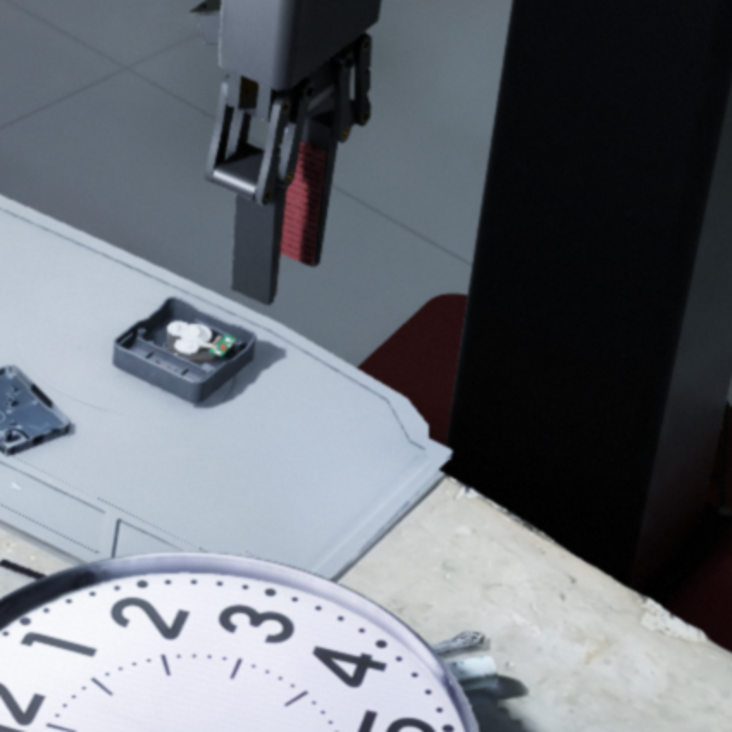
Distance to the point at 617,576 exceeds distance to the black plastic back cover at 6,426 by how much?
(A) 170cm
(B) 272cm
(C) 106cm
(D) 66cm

(D)

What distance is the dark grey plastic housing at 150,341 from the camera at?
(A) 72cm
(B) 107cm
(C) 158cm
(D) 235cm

(C)

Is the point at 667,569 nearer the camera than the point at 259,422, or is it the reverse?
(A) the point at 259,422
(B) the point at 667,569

(A)

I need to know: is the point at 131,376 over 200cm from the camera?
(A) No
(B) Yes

(A)

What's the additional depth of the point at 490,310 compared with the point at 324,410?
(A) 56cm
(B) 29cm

(A)

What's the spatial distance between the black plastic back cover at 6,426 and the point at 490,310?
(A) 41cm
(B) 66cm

(B)

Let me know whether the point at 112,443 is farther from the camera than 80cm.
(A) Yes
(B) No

(A)

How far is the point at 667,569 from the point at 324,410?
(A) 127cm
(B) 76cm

(B)

